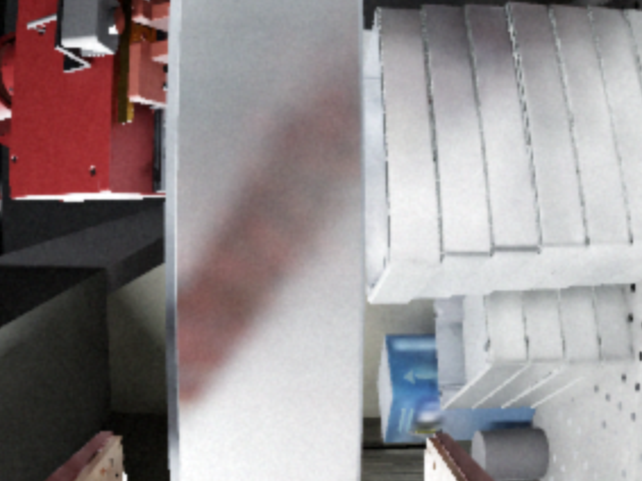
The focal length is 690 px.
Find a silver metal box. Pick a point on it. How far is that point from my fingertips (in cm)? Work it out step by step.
Where the fingertips would meet: pixel (273, 480), depth ≈ 16.5 cm
Silver metal box: pixel (241, 361), depth ≈ 14.6 cm
Ahead = object depth − fingertip depth = 14.6 − 16.5 = -1.9 cm
Right of the fingertips ≈ -0.6 cm
Down from the fingertips ≈ -3.4 cm
Distance = √(ahead² + right² + down²) = √((-1.9)² + (-0.6)² + (-3.4)²) = 3.9 cm
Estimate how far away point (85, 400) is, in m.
1.090
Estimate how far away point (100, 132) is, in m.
0.290
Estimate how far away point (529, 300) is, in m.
0.719
